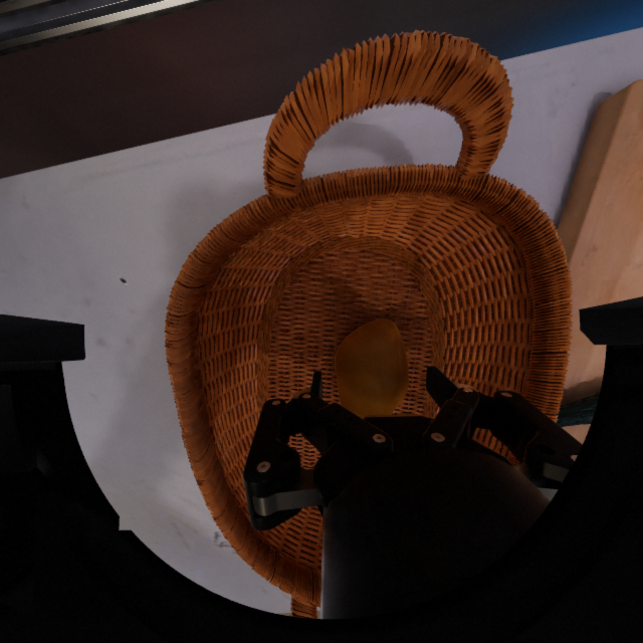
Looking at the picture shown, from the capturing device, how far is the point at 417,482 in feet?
0.20

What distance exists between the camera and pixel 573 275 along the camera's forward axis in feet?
0.64

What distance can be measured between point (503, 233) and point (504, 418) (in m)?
0.12

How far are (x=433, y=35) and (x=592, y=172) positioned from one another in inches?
7.89

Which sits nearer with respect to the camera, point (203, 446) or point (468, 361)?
point (203, 446)

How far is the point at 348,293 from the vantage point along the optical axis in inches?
8.64

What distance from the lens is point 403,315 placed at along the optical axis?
22.2 centimetres

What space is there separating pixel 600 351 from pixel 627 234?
0.322 feet

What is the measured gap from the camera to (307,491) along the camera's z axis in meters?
0.10

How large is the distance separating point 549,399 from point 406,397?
0.11m

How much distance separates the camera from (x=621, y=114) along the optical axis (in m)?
0.17

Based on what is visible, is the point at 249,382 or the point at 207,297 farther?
the point at 249,382

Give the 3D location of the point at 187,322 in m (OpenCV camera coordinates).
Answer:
(-0.085, 0.000, 0.148)

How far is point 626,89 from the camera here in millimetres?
167

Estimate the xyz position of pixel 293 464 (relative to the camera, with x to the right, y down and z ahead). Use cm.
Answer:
(-1.2, 6.0, 9.7)

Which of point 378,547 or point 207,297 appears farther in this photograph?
point 207,297

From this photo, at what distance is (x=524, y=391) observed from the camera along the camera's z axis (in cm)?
17.8
